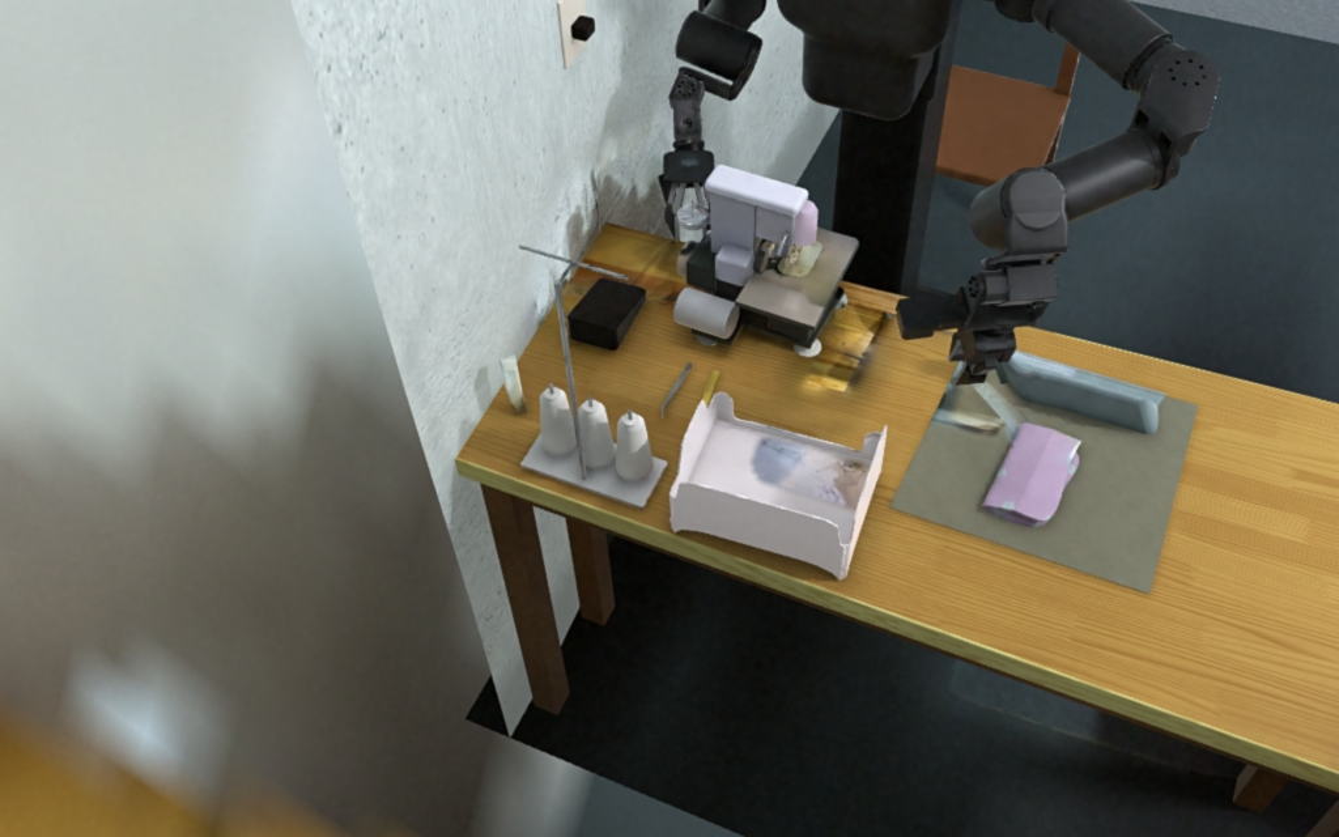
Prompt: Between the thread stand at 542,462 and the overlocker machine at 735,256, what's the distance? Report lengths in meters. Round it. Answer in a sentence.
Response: The 3D distance between the thread stand at 542,462 and the overlocker machine at 735,256 comes to 0.4 m.

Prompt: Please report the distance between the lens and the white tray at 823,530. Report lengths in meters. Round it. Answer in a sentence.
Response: The distance between the camera and the white tray at 823,530 comes out to 1.6 m.

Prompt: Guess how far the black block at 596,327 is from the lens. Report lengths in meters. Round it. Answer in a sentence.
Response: Relative to the camera, the black block at 596,327 sits at a depth of 2.0 m.

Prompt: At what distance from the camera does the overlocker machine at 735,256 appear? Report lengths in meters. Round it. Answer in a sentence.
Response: The overlocker machine at 735,256 lies at roughly 1.9 m from the camera.

